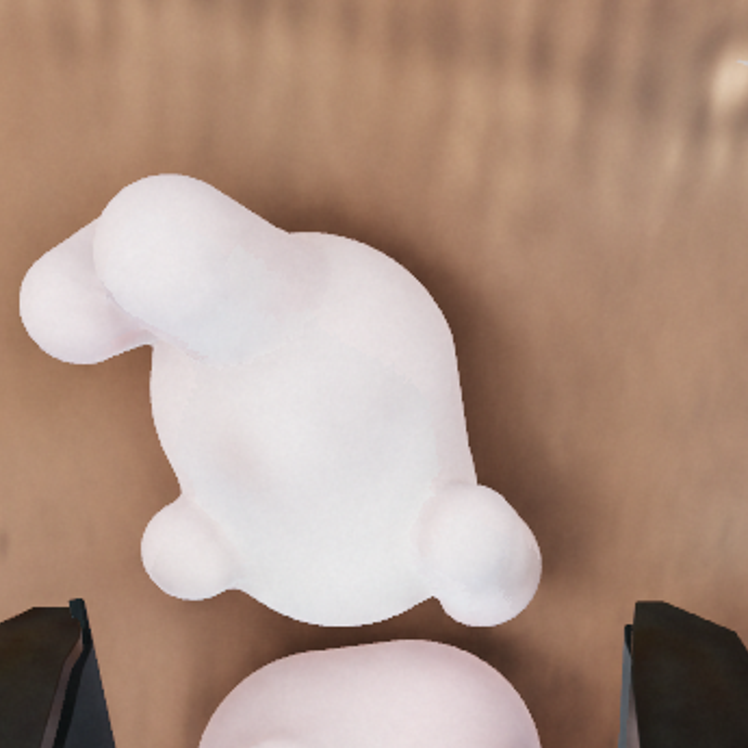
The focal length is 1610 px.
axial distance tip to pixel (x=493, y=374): 2.2 cm
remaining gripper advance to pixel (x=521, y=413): 2.2 cm
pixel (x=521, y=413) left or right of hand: right
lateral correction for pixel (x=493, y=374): right
